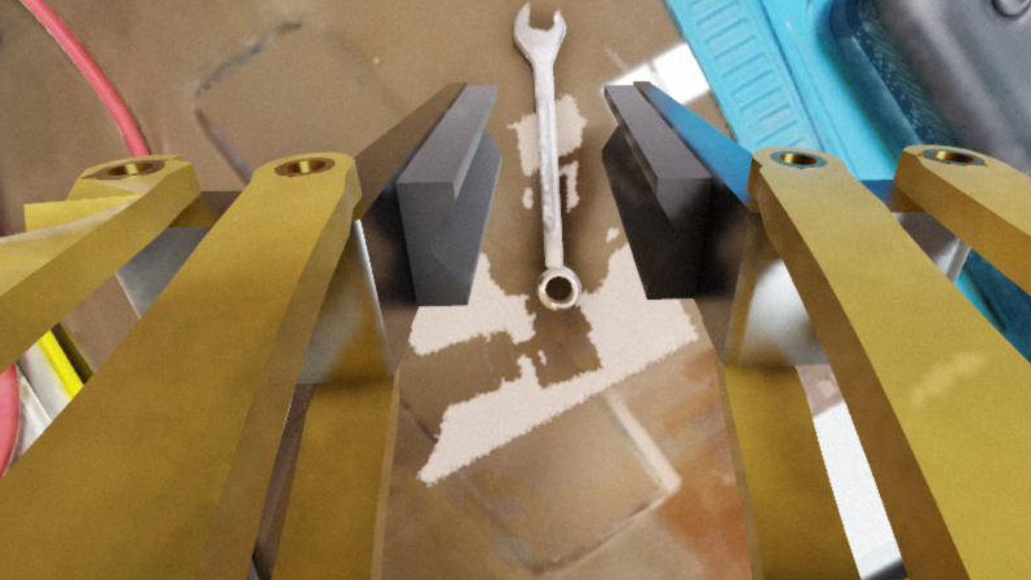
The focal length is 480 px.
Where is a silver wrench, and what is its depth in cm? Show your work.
Pixel: (538, 40)
Edges: (539, 30), (556, 311)
Apparent size = √((556 − 539)² + (311 − 30)²) = 282 px
Actual size ≈ 9.3 cm
Depth = focal length × actual size / apparent size = 480 × 9.3 / 282 = 15.8 cm
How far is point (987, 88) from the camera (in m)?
0.136
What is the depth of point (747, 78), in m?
0.163
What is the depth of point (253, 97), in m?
0.159
